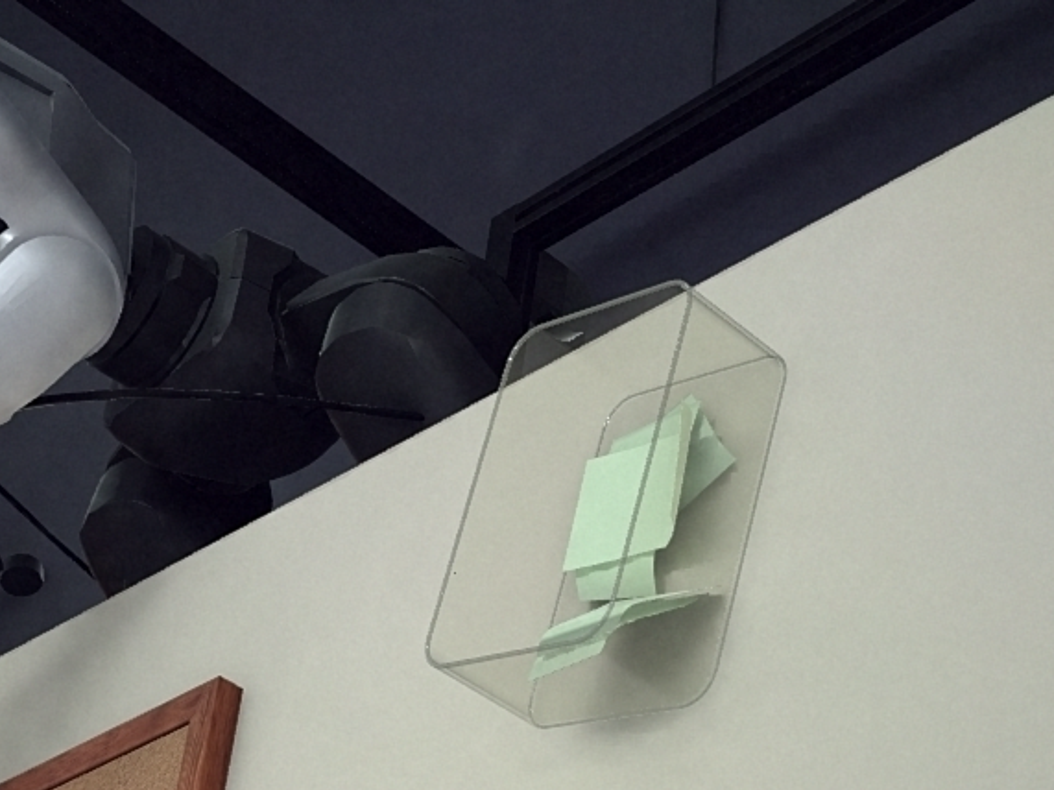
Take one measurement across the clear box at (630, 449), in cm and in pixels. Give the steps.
Physical size ~ 17.3 cm
Opposite edges: (550, 728), (680, 280)
Size in pixels = sqrt((680 - 550)**2 + (728 - 280)**2) = 466 px
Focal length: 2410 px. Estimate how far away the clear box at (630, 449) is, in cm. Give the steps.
Depth = focal length * physical size / size in pixels = 2410 * 17.3 / 466 = 89.5 cm
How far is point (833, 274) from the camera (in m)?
0.91
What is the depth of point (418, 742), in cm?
97.3
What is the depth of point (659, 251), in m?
2.45
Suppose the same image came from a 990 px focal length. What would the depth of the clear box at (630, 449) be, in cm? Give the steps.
Depth = focal length * physical size / size in pixels = 990 * 17.3 / 466 = 36.8 cm
